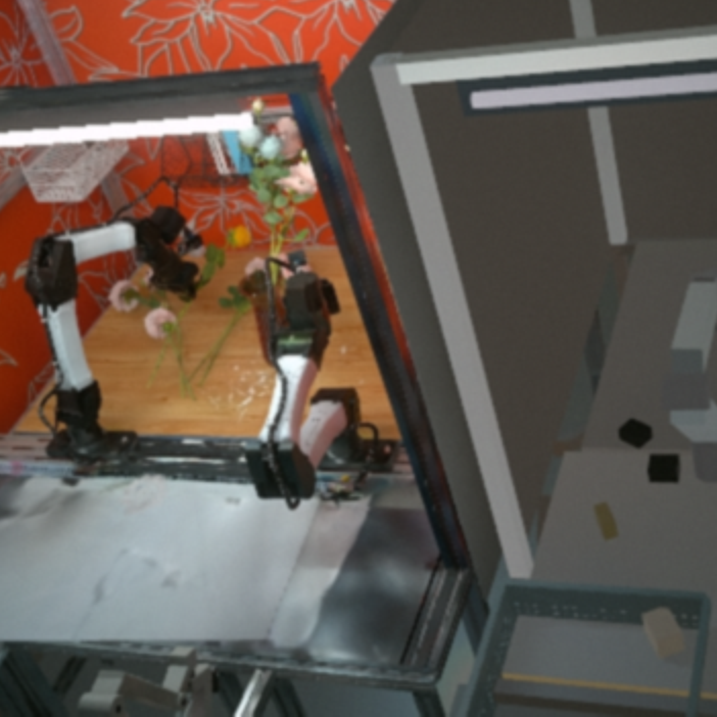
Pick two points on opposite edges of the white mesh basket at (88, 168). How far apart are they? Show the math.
True size ≈ 21.0 cm
Opposite edges: (24, 175), (113, 167)
Apparent size = √((113 - 24)² + (175 - 167)²) = 89 px
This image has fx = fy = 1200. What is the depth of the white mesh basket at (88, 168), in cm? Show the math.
Depth = focal length · true size / apparent size = 1200 · 21.0 / 89 = 283.1 cm
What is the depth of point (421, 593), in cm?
207.2
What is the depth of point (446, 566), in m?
2.107
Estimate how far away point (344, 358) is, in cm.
267.9
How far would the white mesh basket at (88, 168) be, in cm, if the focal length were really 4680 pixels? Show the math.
Depth = focal length · true size / apparent size = 4680 · 21.0 / 89 = 1104.3 cm
